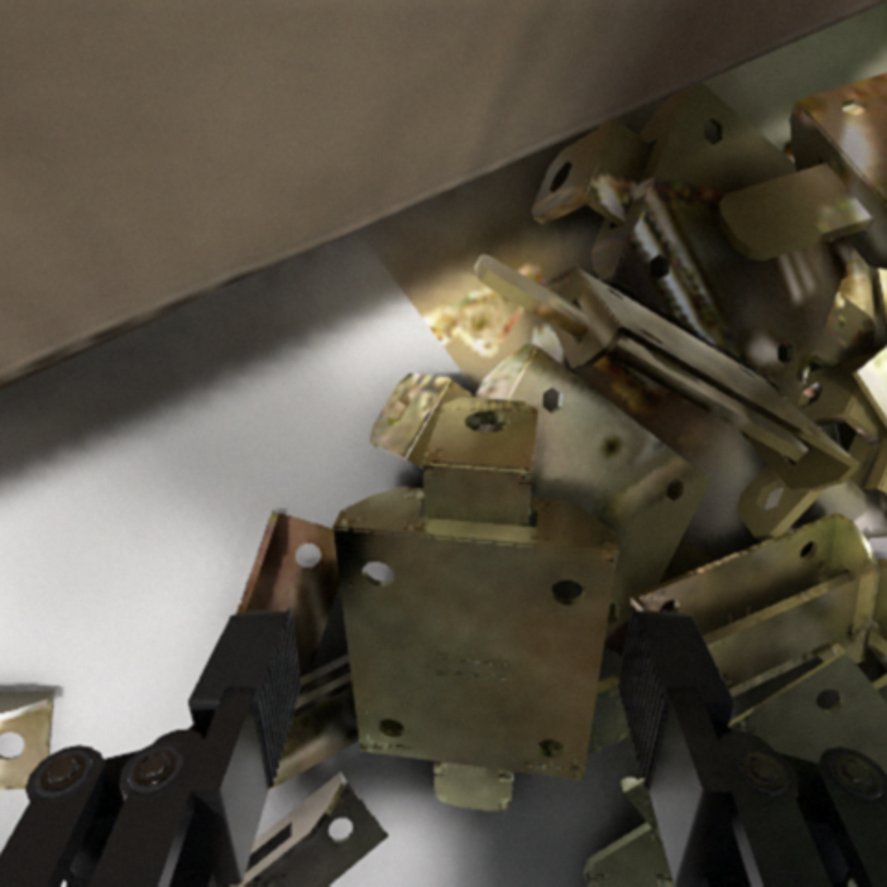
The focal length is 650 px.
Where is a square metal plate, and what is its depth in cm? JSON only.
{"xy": [485, 583], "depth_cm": 9.4}
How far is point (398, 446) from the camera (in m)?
0.11
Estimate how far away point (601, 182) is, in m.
0.12
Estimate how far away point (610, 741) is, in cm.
12.8
